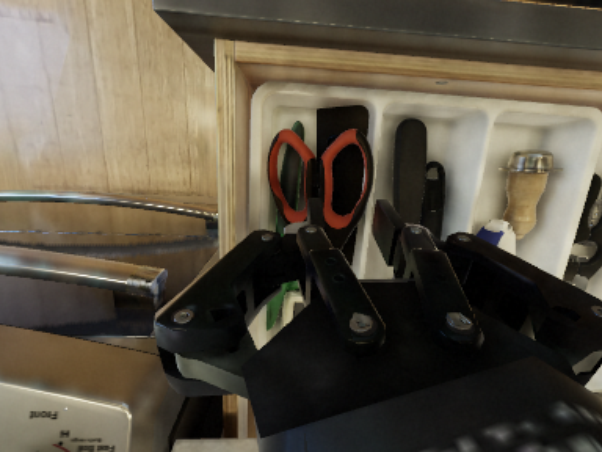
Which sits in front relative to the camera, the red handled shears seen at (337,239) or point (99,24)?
red handled shears seen at (337,239)
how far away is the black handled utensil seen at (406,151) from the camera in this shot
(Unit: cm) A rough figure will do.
26
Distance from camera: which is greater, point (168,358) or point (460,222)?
point (460,222)
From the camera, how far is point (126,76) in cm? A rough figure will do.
94
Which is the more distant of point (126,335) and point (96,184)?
point (96,184)
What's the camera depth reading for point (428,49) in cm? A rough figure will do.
17
